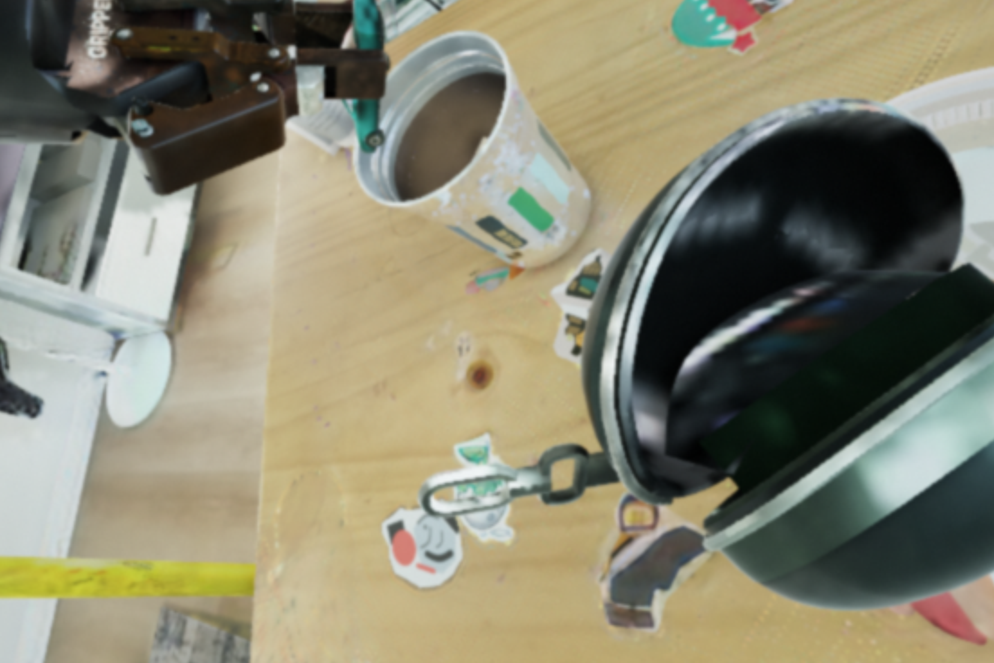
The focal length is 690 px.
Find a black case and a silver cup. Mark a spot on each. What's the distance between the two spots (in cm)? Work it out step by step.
Black case: pixel (787, 226), depth ~ 20.9 cm
Silver cup: pixel (528, 218), depth ~ 38.2 cm
Difference in the image plane ~ 6.5 cm
Depth difference = 38.2 - 20.9 = 17.3 cm
Distance = sqrt(difference in the image plane**2 + depth difference**2) = sqrt(6.5**2 + 17.3**2) = 18.5 cm
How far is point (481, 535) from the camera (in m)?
0.41
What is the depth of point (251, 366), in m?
2.11
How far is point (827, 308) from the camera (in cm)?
18.0
